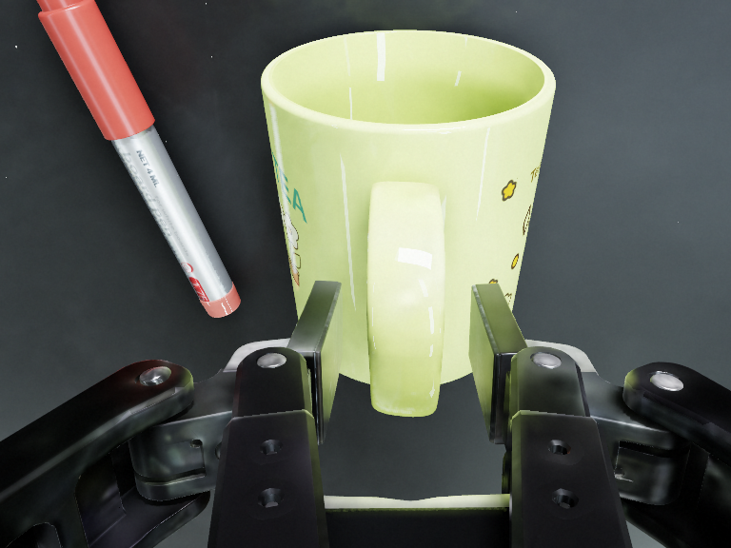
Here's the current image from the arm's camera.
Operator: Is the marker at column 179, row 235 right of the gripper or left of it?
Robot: Left.
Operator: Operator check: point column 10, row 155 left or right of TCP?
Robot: Left.
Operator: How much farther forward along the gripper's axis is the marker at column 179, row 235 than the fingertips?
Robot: 8.8 cm.
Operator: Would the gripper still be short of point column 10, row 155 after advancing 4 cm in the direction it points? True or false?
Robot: True.
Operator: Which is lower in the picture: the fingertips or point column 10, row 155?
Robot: The fingertips.
